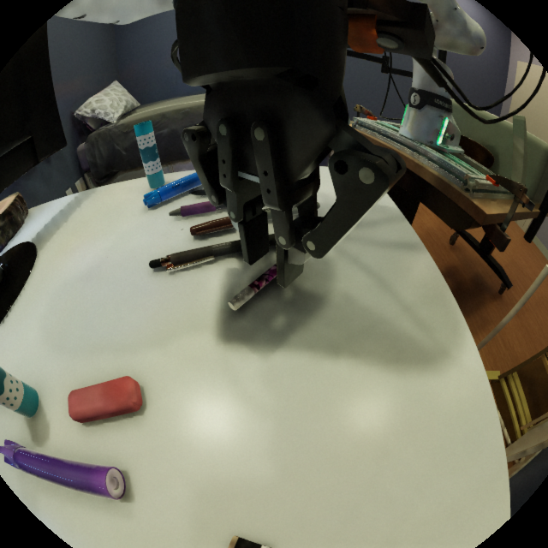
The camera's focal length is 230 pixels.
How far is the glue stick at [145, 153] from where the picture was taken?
26.6 centimetres

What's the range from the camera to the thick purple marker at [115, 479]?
6.9 centimetres

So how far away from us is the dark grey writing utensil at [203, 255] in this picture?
18.9 centimetres

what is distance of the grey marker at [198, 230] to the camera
21.1 centimetres

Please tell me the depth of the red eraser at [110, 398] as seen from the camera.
10.0 centimetres

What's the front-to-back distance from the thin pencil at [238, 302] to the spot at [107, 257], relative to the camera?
4.7 centimetres

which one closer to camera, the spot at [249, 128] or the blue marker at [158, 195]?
the spot at [249, 128]

